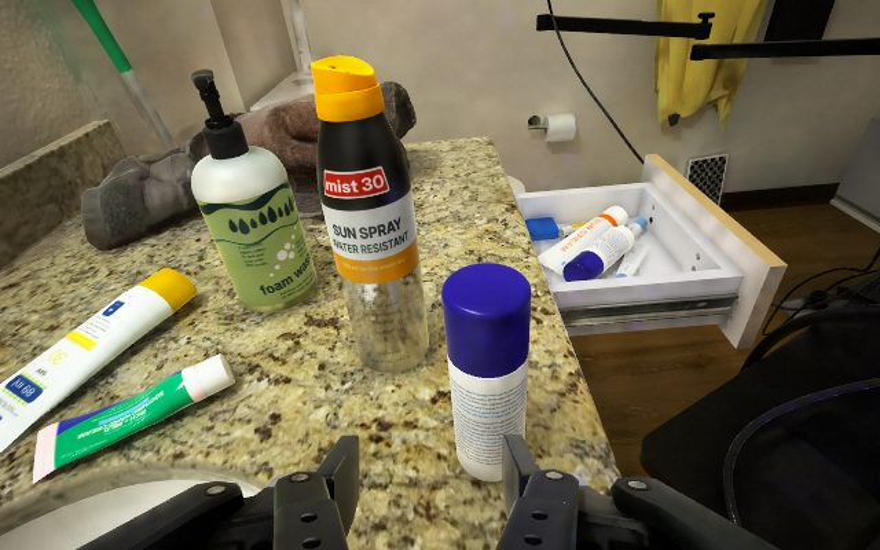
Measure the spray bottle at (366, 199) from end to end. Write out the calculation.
Real span ≈ 19.2 cm
Endpoints: (338, 56), (401, 371)
Span in pixels = sqrt((401 - 338)^2 + (371 - 56)^2) = 321 px
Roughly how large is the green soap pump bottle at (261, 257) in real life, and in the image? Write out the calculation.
Real span ≈ 12.6 cm
Endpoints: (232, 158), (278, 312)
Span in pixels = sqrt((278 - 232)^2 + (312 - 158)^2) = 161 px
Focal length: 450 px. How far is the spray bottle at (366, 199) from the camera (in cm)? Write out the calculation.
Depth = focal length * real span / span in pixels = 450 * 19.2 / 321 = 26.9 cm
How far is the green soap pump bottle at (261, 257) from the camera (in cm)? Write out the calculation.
Depth = focal length * real span / span in pixels = 450 * 12.6 / 161 = 35.2 cm
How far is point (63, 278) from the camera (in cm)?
45.0
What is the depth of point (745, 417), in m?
0.394
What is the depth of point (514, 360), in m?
0.192
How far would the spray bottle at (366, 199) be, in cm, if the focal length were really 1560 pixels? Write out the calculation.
Depth = focal length * real span / span in pixels = 1560 * 19.2 / 321 = 93.3 cm
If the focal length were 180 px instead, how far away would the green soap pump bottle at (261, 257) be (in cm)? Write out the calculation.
Depth = focal length * real span / span in pixels = 180 * 12.6 / 161 = 14.1 cm
